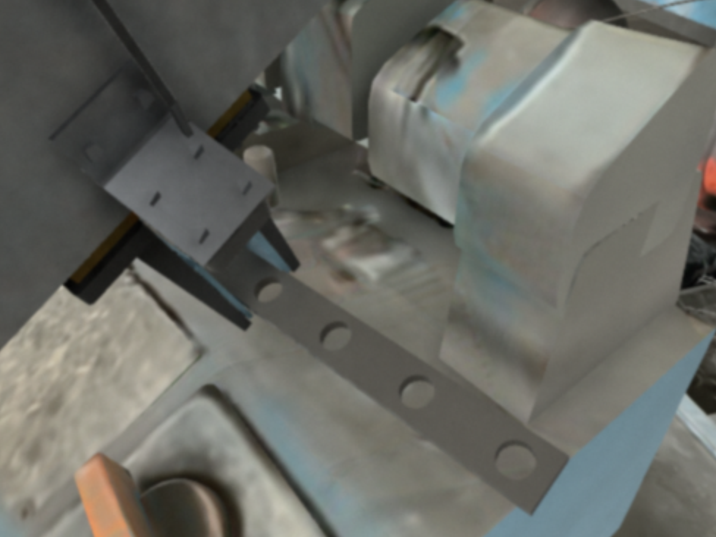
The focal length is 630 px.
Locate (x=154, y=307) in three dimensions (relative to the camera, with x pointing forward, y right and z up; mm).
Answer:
(286, -92, -18)

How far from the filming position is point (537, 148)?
18.6 centimetres

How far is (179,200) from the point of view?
15.6 centimetres

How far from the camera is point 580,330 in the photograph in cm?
21.7

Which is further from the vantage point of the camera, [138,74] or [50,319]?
[50,319]

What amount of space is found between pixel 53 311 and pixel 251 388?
0.127m

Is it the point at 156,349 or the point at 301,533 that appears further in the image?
the point at 156,349

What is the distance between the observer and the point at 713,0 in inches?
40.41

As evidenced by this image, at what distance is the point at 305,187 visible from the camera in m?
0.363

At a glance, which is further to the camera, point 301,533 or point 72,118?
point 301,533

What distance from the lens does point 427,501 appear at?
20.5cm

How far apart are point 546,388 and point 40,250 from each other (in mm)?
167

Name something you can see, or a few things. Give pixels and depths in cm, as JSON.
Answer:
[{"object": "dark perforated flat bar", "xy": [462, 426], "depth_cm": 18.5}]

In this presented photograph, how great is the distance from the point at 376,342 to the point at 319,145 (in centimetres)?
20.6

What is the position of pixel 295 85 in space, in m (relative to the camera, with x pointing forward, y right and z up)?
(0.264, -0.026, 0.077)

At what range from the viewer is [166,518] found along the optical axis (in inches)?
8.35

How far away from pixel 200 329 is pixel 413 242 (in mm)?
114

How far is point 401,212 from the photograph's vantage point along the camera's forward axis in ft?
1.117
